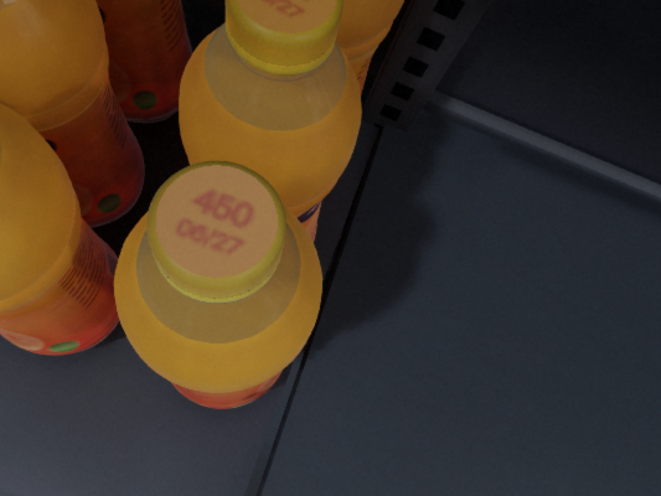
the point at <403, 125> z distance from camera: 15 inches
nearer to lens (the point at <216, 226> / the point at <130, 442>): the point at <216, 226>
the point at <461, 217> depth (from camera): 15 inches
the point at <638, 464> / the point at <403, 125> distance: 10 inches
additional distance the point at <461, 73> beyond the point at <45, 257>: 6 inches
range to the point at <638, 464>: 14 inches
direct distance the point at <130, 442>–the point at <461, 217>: 9 inches
